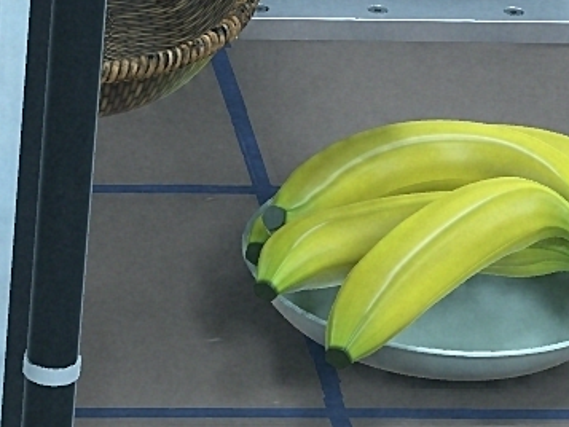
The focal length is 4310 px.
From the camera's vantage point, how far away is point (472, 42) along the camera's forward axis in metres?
2.48

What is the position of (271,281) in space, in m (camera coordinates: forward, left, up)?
(2.068, 0.006, -0.032)

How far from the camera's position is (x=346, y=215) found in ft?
6.90

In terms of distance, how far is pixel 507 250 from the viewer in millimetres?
2119

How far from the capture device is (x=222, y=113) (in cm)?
236.8

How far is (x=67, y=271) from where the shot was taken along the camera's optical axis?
1.44 meters

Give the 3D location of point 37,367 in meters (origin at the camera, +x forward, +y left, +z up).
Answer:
(1.459, 0.084, -0.052)

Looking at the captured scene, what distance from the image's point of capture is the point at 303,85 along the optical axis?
2411 millimetres

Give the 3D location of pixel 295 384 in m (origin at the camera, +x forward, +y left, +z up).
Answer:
(2.100, -0.005, -0.083)

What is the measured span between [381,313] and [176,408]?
11.0 cm

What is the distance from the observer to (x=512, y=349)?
2143 mm

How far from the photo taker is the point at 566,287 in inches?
86.74

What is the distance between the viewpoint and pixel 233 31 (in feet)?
6.57
